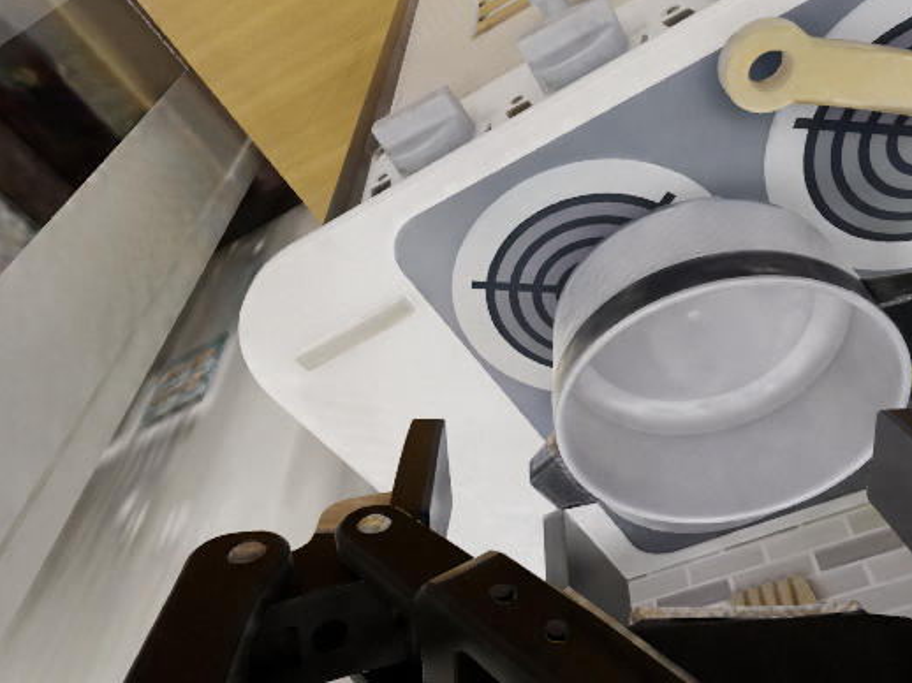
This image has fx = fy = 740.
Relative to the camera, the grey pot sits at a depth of 33.4 cm.
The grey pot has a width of 12.7 cm.
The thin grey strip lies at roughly 31.1 cm from the camera.
